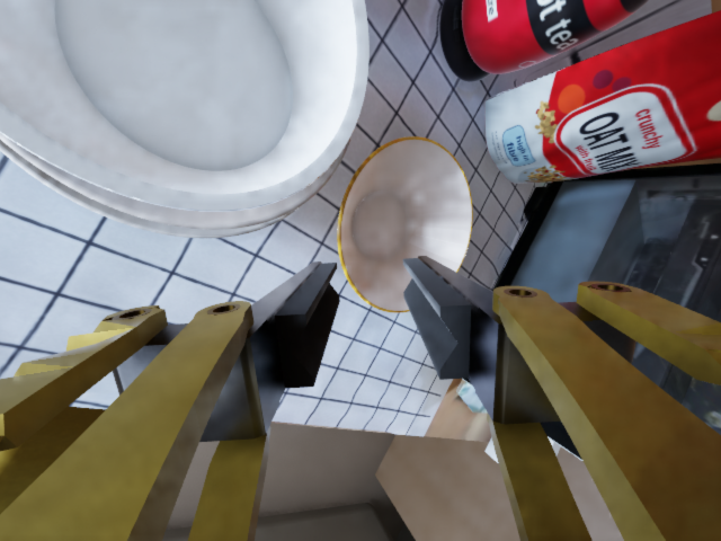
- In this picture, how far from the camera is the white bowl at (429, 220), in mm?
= 286
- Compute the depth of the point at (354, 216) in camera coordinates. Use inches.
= 10.3
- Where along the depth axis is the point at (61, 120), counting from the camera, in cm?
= 10.2
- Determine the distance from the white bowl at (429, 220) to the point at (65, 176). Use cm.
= 26.5
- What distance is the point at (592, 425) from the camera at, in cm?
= 2.0
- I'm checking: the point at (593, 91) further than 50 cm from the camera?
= No.
